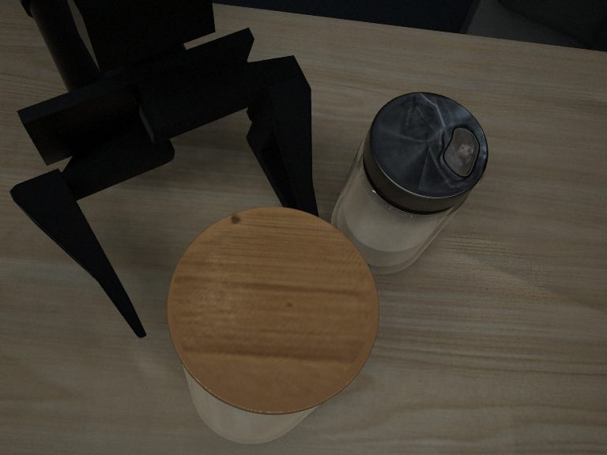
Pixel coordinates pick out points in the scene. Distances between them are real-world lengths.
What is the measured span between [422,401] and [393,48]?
0.232m

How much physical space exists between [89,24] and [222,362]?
112 mm

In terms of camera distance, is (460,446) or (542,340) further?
(542,340)

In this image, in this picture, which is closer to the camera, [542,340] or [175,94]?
[175,94]

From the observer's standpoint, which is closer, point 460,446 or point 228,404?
point 228,404

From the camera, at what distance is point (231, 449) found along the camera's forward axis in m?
0.343

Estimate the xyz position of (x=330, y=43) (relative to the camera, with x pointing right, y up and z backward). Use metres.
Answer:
(0.018, 0.122, -0.445)

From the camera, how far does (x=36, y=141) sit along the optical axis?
11.31 inches

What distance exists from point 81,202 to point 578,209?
30.3cm

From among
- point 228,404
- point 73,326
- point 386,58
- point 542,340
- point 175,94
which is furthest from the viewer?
point 386,58

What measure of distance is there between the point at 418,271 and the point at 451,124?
114 mm

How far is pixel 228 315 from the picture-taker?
210 millimetres

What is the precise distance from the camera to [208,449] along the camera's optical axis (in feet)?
1.123

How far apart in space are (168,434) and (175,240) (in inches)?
4.18

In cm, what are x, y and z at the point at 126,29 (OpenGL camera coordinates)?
(-5.7, 6.3, -21.3)

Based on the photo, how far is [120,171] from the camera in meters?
0.312

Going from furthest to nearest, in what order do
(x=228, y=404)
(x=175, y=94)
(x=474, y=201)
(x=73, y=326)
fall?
(x=474, y=201)
(x=73, y=326)
(x=175, y=94)
(x=228, y=404)

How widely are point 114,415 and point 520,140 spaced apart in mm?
298

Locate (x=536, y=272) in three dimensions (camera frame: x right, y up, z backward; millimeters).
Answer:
(140, -27, -401)

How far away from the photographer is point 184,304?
209 mm

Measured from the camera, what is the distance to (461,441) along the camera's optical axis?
359 millimetres

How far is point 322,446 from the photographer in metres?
0.349

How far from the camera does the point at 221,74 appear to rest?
0.287 meters
